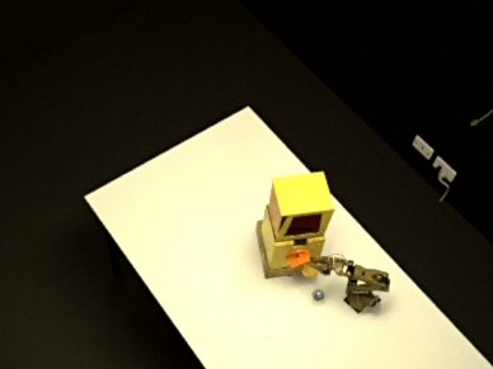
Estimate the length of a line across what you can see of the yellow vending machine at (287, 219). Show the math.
Actual size: about 25.1 cm
Opposite edges: (264, 215), (327, 226)
Apparent size = sqrt((327 - 264)^2 + (226 - 215)^2) = 64 px
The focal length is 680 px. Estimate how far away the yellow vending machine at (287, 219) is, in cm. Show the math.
Depth = focal length * actual size / apparent size = 680 * 25.1 / 64 = 266.7 cm
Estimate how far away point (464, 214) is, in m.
3.73
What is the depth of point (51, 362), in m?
3.35
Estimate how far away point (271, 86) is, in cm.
426.0
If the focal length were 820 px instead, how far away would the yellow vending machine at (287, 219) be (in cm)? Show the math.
Depth = focal length * actual size / apparent size = 820 * 25.1 / 64 = 321.6 cm
